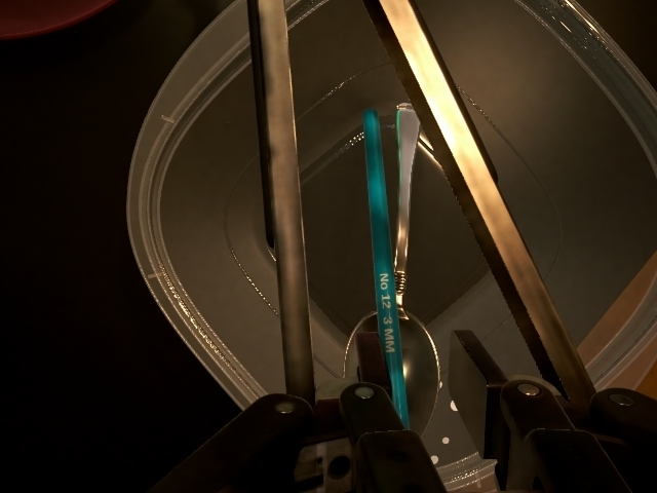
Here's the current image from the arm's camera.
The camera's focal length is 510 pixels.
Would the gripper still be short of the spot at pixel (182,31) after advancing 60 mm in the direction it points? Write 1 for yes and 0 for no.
1
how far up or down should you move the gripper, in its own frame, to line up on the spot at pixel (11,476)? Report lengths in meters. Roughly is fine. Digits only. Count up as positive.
-0.09
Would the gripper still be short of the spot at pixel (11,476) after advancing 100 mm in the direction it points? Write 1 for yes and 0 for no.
0
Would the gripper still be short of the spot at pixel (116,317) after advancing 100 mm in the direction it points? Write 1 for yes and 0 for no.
0
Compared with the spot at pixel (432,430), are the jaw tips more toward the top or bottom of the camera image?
top
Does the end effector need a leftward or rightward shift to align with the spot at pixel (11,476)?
left
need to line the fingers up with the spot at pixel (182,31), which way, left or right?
left
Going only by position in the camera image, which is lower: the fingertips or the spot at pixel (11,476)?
the spot at pixel (11,476)
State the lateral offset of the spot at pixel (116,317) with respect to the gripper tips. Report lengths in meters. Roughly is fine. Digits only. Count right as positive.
-0.13
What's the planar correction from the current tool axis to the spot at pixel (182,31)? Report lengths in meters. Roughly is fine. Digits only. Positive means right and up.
-0.09, 0.12
